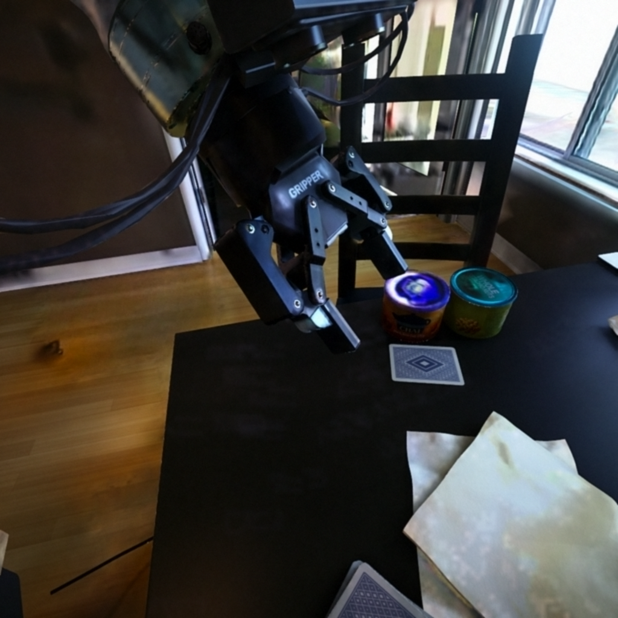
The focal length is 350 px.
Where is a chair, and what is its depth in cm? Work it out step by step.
Position in the image: (507, 112)
Opposite edges: (340, 114), (514, 156)
Size in the image = √((514 − 340)² + (156 − 114)²) = 179 px
Physical size ≈ 41.5 cm
Depth = focal length × physical size ÷ size in the image = 350 × 41.5 ÷ 179 = 81.1 cm
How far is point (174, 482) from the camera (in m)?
0.357
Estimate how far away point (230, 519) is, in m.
0.329
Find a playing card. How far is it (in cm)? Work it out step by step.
Position in the image: (417, 366)
Opposite edges: (390, 362), (459, 366)
Size in the image = √((459 − 390)² + (366 − 362)²) = 69 px
Physical size ≈ 8.8 cm
Depth = focal length × physical size ÷ size in the image = 350 × 8.8 ÷ 69 = 44.6 cm
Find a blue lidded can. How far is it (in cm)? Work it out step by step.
Position in the image: (402, 324)
Opposite edges: (381, 314), (439, 325)
Size in the image = √((439 − 381)² + (325 − 314)²) = 59 px
Physical size ≈ 8.0 cm
Depth = focal length × physical size ÷ size in the image = 350 × 8.0 ÷ 59 = 47.5 cm
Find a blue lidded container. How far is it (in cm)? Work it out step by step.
Position in the image: (416, 288)
Opposite edges: (384, 284), (449, 297)
Size in the image = √((449 − 384)² + (297 − 284)²) = 66 px
Physical size ≈ 8.6 cm
Depth = focal length × physical size ÷ size in the image = 350 × 8.6 ÷ 66 = 45.6 cm
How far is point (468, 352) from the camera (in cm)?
47.4
